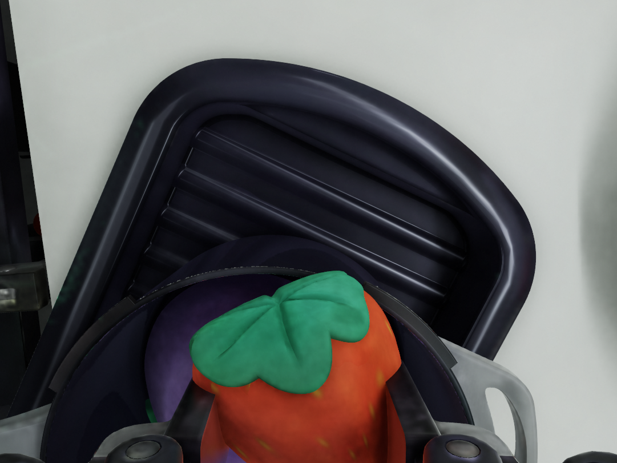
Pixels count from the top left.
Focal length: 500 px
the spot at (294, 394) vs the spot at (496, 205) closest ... The spot at (294, 394)
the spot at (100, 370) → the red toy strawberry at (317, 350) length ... 8.8 cm
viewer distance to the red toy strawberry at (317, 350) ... 9.8 cm
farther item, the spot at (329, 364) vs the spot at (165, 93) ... The spot at (165, 93)
